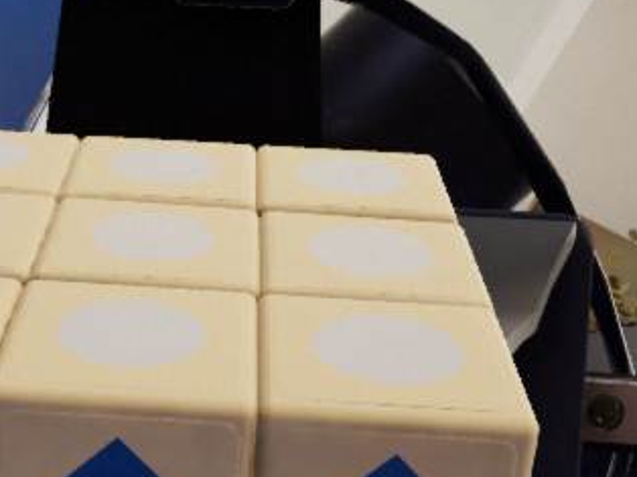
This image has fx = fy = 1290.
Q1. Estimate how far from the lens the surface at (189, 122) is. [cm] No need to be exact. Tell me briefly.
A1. It's 23 cm away.

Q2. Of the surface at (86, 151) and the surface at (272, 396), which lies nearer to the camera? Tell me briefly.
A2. Looks like the surface at (272, 396).

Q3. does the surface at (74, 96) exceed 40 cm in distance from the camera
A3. No.

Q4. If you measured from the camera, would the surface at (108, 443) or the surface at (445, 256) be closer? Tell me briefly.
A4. It looks like the surface at (108, 443) is nearer.

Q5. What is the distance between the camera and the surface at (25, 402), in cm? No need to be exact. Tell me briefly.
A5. The surface at (25, 402) sits about 9 cm away.

